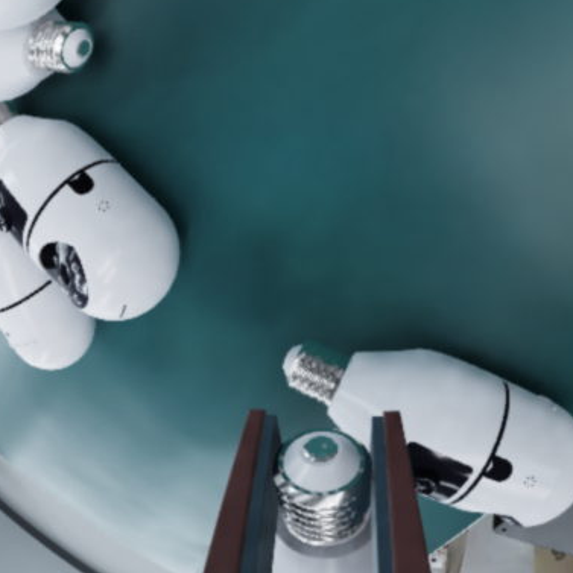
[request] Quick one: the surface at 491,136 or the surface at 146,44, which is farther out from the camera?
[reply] The surface at 146,44
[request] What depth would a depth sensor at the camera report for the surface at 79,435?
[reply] 16.5 in
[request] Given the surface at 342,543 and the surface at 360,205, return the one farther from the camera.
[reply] The surface at 360,205
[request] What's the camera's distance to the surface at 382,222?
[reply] 7.0 in
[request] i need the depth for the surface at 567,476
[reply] 5.4 in
